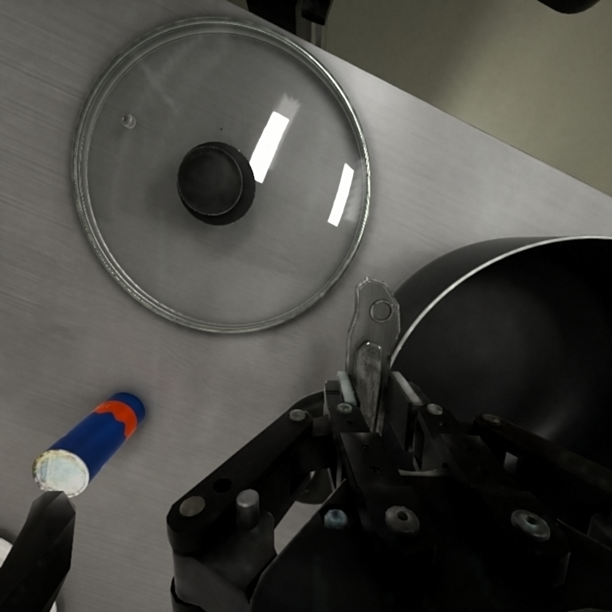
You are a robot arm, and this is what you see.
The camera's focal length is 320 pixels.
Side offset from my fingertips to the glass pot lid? left: 8.8 centimeters
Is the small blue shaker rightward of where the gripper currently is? no
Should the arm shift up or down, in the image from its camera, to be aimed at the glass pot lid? up
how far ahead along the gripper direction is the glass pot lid 7.6 centimeters
